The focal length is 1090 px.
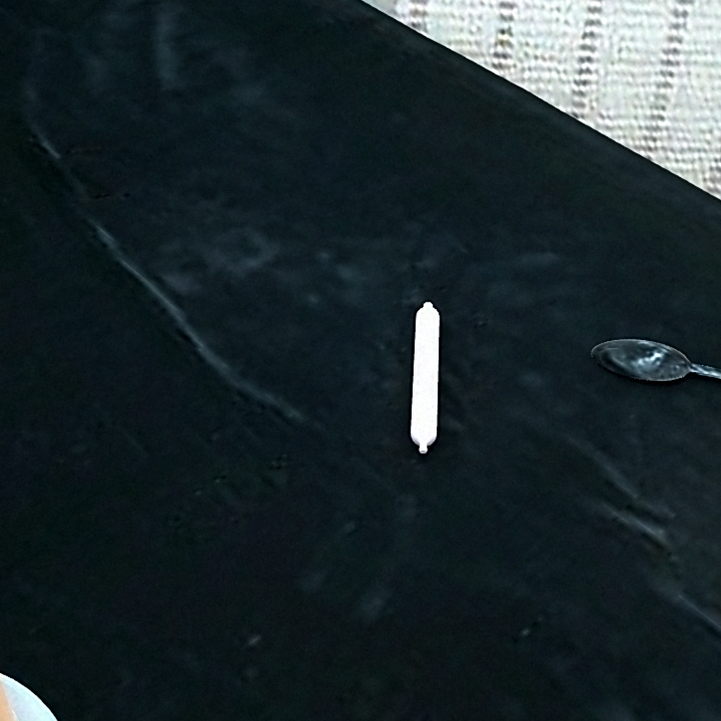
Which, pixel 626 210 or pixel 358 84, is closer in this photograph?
pixel 626 210

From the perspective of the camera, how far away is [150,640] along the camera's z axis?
0.404m

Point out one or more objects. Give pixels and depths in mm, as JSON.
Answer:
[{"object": "silver metal spoon", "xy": [624, 358], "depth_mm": 512}, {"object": "white cylinder", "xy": [429, 333], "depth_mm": 514}]

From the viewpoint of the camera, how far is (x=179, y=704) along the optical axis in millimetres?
386

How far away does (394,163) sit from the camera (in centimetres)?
63.9

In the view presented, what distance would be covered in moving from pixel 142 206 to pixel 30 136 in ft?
0.333

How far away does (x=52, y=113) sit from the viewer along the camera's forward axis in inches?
26.35

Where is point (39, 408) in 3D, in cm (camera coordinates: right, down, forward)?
(-14.2, 2.1, 48.9)

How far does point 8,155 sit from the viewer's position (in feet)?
2.083

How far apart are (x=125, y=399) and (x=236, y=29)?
359 millimetres

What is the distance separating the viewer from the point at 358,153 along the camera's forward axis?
64.6 centimetres

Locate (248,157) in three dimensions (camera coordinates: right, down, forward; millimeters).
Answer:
(-65, -118, 640)

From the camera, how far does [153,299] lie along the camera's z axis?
54.5 cm

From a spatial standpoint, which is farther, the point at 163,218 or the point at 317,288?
the point at 163,218

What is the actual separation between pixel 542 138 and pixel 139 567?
36.8cm

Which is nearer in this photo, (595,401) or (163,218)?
(595,401)

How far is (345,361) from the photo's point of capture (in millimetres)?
515

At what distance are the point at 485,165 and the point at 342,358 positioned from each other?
7.28 inches
